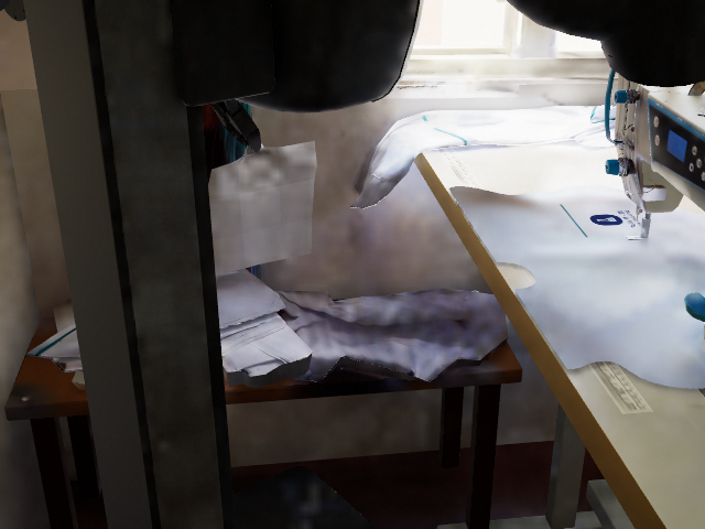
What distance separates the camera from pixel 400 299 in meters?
1.717

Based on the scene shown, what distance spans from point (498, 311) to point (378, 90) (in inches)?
36.65

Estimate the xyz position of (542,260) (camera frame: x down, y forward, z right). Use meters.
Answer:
(-0.005, 1.108, 0.241)

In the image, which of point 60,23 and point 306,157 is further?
point 306,157

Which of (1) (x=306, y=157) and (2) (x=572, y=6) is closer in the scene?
(2) (x=572, y=6)

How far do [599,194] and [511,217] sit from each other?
173 mm

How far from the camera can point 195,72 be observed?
711 millimetres

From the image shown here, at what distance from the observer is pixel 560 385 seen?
2.918 ft

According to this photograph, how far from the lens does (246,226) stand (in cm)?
146.9

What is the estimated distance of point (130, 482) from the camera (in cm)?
89.1

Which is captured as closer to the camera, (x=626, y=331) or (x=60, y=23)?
(x=60, y=23)

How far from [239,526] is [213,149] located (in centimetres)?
67.2

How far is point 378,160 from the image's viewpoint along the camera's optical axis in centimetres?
159.6

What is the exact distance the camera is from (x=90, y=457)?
1.807 meters

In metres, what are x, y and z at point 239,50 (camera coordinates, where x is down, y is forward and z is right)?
(-0.179, 0.729, -0.094)

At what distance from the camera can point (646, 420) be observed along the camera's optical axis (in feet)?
2.629

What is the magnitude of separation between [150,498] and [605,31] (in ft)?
2.118
